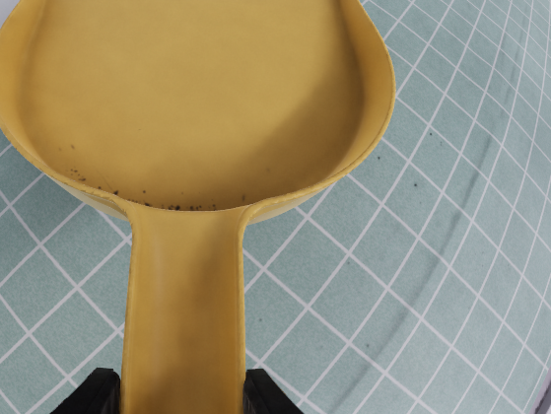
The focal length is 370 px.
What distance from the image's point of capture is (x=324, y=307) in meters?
0.245

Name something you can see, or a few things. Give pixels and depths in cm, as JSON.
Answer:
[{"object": "yellow dustpan", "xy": [257, 71], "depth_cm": 16.9}]

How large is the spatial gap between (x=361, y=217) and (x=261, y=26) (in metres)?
0.152

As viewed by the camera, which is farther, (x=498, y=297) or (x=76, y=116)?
(x=498, y=297)

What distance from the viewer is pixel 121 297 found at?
0.708 ft

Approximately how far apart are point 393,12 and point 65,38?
329 millimetres

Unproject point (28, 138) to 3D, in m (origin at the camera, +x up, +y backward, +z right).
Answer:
(0.027, -0.127, -0.101)

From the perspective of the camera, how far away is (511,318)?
0.276m

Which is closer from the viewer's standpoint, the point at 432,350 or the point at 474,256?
the point at 432,350

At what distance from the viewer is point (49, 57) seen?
0.145 metres

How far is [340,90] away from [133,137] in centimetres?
10.2

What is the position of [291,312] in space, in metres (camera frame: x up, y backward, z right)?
(-0.069, -0.239, 0.012)

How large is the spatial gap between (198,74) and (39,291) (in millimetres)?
171

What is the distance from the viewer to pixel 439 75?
332 mm

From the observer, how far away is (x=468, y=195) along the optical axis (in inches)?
11.70

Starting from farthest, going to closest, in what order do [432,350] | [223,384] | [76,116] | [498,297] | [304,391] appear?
[498,297]
[432,350]
[304,391]
[76,116]
[223,384]

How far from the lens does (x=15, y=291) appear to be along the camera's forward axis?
19.8cm

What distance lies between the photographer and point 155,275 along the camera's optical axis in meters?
0.095
